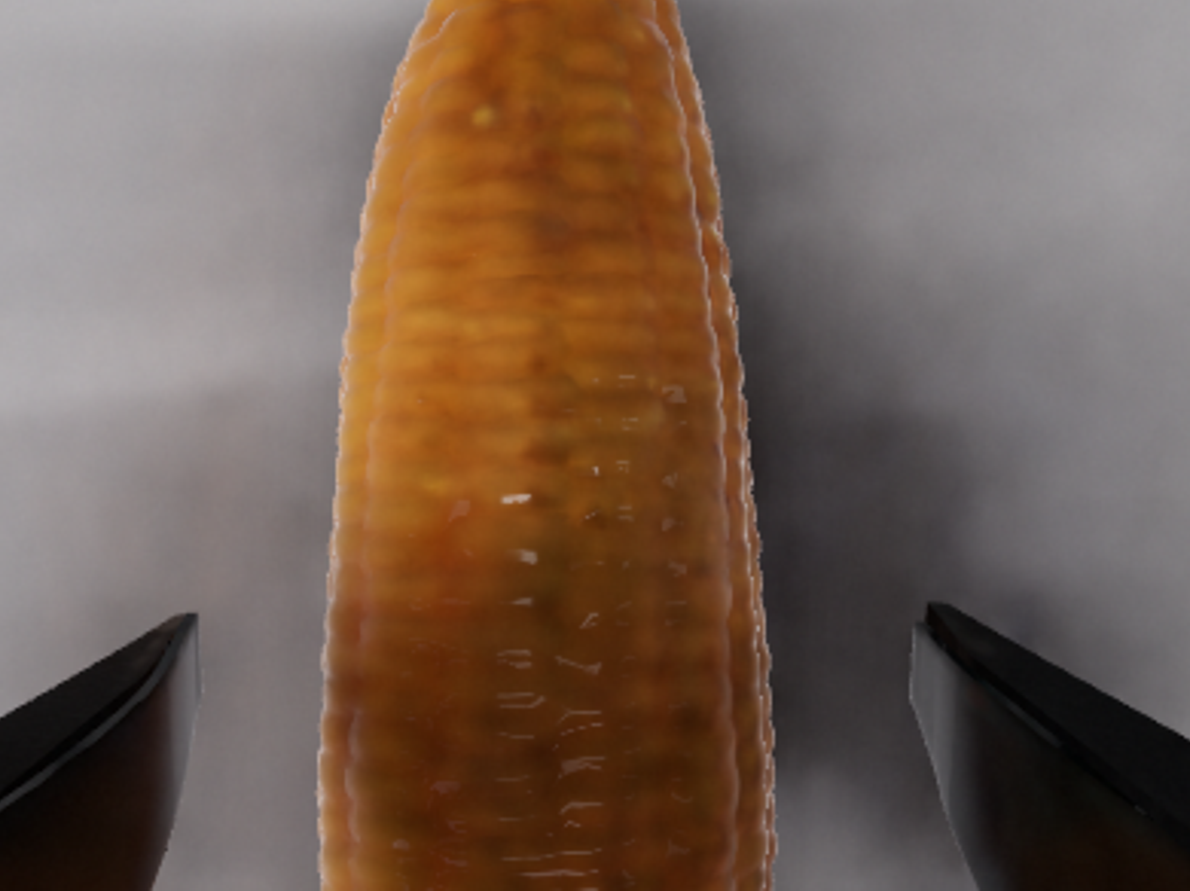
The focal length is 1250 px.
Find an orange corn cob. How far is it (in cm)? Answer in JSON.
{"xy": [465, 611], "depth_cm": 11.5}
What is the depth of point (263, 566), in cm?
16.2
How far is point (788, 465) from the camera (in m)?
0.163
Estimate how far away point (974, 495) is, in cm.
16.2
